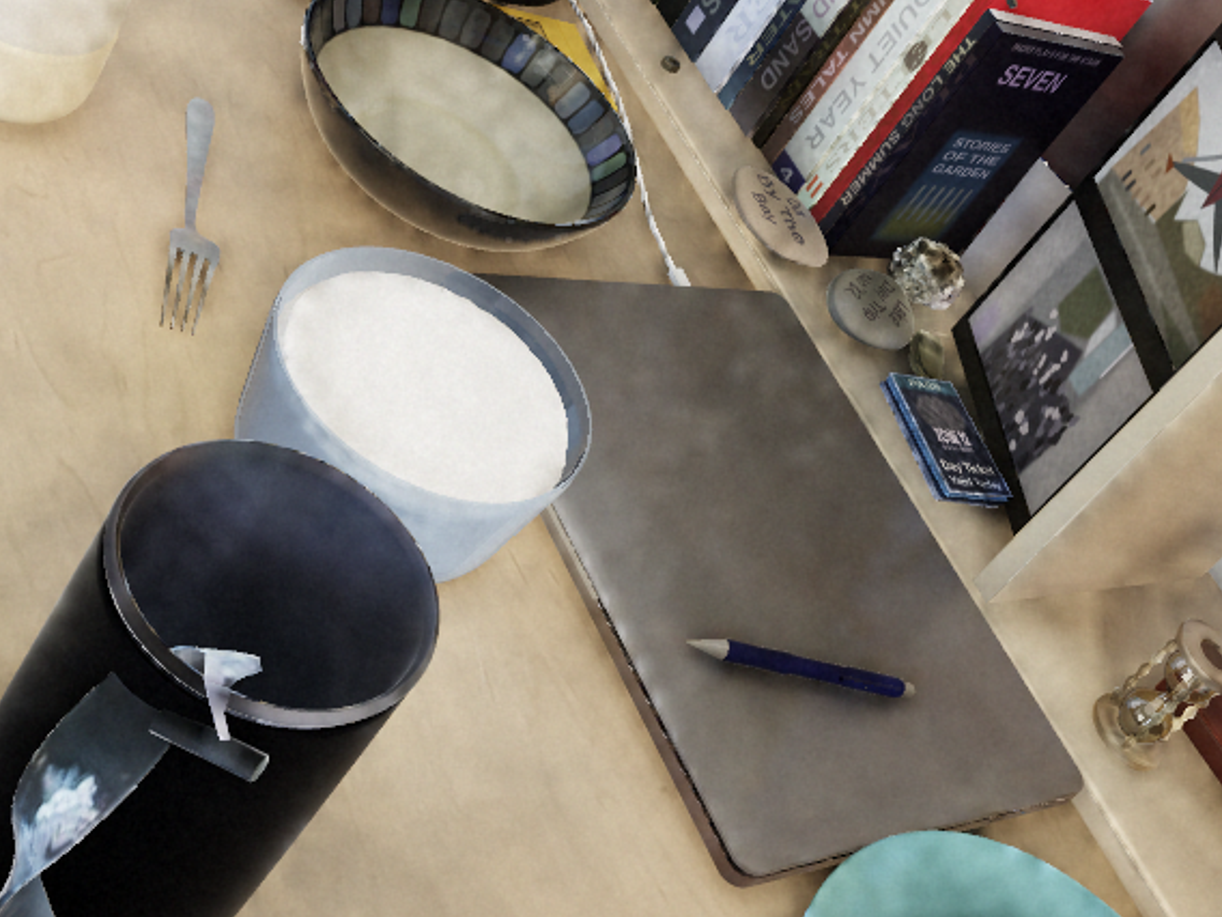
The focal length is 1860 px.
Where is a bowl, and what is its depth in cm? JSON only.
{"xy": [495, 125], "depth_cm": 109.7}
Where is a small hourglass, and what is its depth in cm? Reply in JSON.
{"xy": [1205, 679], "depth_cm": 97.7}
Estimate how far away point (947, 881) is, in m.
0.88
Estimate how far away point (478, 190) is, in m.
1.05
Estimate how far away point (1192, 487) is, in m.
1.06
